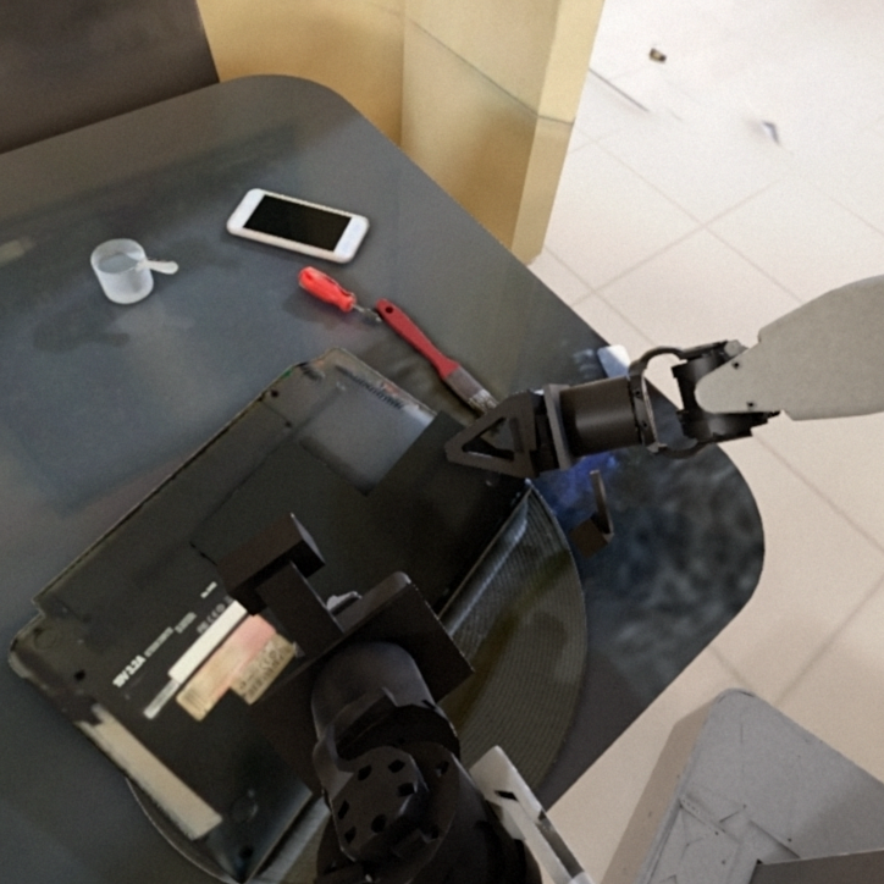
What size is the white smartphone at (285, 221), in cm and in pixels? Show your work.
Physical span ~ 14.6 cm
Endpoints: (237, 209), (360, 242)
Apparent span = sqrt((360 - 237)**2 + (242 - 209)**2) = 127 px
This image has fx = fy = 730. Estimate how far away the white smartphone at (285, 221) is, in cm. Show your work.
Depth = focal length * physical span / apparent span = 730 * 14.6 / 127 = 83.9 cm
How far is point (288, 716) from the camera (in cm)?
37.5
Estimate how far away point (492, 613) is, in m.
0.597
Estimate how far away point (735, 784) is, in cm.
100.9
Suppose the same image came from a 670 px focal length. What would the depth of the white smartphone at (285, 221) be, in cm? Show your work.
Depth = focal length * physical span / apparent span = 670 * 14.6 / 127 = 77.0 cm
